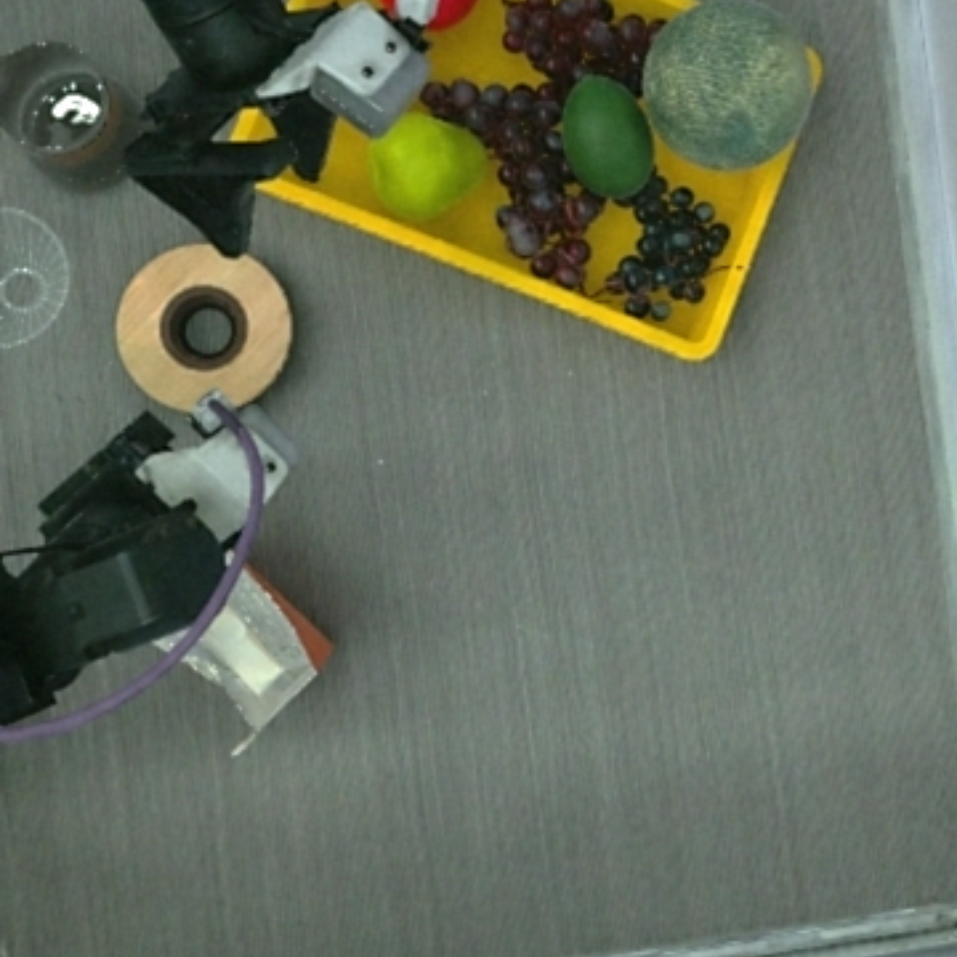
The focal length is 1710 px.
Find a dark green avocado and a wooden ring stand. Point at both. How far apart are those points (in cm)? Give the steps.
Dark green avocado: pixel (599, 105), depth ≈ 120.5 cm
Wooden ring stand: pixel (243, 293), depth ≈ 122.7 cm
Gap across the image ≈ 28.8 cm
Depth gap = 122.7 − 120.5 = 2.2 cm
Distance = √(gap across the image² + depth gap²) = √(28.8² + 2.2²) = 28.9 cm
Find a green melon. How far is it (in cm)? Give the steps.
Pixel: (732, 112)
Edges: (643, 85), (794, 29)
Size in the image = √((794 − 643)² + (85 − 29)²) = 161 px
True size ≈ 11.3 cm
Distance from the camera = focal length × true size ÷ size in the image = 1710 × 11.3 ÷ 161 = 120.0 cm
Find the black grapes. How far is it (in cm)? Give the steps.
Pixel: (655, 248)
Edges: (635, 247), (728, 225)
Size in the image = √((728 − 635)² + (247 − 225)²) = 96 px
True size ≈ 7.2 cm
Distance from the camera = focal length × true size ÷ size in the image = 1710 × 7.2 ÷ 96 = 128.2 cm
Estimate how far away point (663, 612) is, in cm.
127.8
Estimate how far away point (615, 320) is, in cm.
122.7
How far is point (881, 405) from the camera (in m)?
1.315
